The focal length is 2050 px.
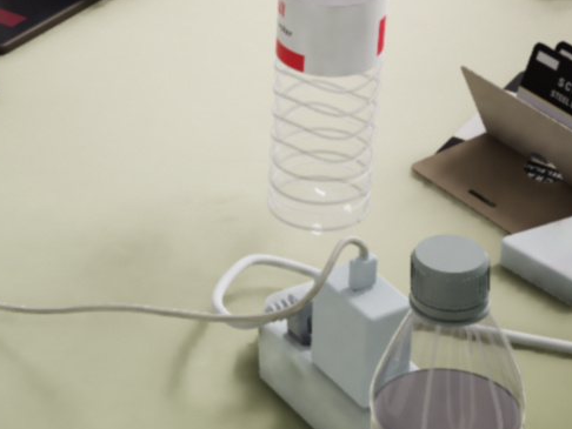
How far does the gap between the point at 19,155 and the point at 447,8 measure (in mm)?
368

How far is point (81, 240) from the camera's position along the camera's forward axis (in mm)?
1230

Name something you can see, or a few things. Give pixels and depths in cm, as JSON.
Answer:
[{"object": "open packaging card", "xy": [493, 169], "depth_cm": 130.4}, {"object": "clear water bottle", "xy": [433, 374], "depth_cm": 81.1}]

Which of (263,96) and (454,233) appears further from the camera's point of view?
(263,96)

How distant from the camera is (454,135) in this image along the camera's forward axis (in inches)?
52.88

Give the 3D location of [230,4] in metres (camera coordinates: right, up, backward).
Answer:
(-0.041, 0.155, -1.506)

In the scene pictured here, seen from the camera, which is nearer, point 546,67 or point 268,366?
point 268,366

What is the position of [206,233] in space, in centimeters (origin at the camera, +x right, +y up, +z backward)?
(-4.8, -1.1, -124.0)

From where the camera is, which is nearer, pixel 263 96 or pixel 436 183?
pixel 436 183

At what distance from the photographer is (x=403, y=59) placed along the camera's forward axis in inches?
56.67

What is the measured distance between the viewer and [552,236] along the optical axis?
1.21m

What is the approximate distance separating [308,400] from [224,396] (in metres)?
0.05

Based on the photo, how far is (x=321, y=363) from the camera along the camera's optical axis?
106.9 cm

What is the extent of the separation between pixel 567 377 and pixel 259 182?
0.864ft

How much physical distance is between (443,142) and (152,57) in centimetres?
22.5

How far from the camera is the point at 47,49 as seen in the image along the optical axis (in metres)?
1.44

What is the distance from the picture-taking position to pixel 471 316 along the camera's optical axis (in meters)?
0.81

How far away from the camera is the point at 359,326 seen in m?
1.02
